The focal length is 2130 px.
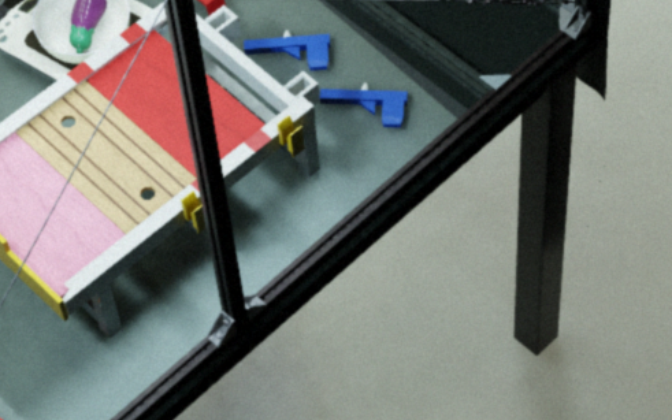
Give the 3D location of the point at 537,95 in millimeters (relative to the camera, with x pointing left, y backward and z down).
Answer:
(-247, -2610, -141)

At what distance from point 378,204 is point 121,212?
0.310 meters

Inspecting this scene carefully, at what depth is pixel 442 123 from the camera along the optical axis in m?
2.569

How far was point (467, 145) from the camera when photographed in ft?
8.375

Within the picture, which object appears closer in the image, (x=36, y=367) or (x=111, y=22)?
(x=36, y=367)

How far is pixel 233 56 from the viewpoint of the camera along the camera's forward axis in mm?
2497

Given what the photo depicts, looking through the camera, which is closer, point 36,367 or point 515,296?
point 36,367

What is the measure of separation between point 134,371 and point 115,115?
295mm

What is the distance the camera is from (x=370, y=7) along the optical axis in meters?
2.650

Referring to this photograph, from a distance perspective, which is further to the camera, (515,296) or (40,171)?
(515,296)

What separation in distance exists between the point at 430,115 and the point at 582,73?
293 millimetres

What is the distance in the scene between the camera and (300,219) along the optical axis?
2506mm

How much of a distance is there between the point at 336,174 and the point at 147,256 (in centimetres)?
24.5

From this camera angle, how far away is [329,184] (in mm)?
2531

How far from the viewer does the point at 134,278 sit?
247.4 cm

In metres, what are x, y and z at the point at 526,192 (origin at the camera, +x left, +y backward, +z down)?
(-0.261, -2.913, -0.024)

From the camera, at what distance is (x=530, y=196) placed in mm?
2911
